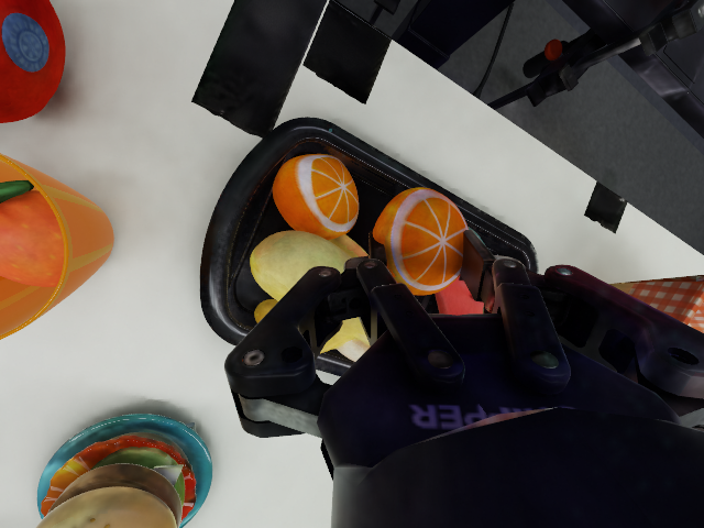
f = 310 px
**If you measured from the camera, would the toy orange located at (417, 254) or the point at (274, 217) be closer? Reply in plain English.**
Should be the toy orange located at (417, 254).

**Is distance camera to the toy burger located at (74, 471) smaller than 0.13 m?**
No.

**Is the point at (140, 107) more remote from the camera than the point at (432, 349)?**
Yes.

